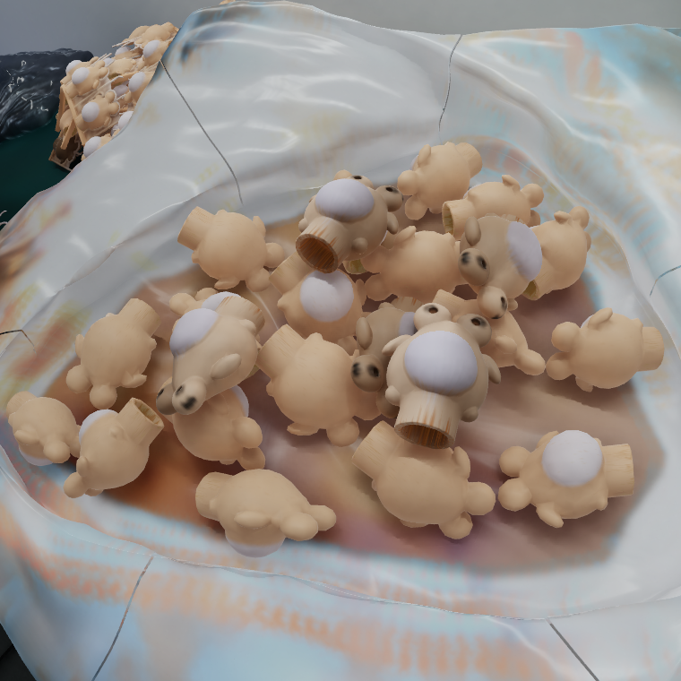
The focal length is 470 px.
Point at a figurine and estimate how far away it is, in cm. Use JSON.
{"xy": [627, 343], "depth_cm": 14.9}
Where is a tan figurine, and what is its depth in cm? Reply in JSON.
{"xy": [495, 245], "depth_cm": 14.3}
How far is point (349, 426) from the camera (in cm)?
16.1
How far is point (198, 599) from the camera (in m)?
0.12
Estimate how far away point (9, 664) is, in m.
0.45
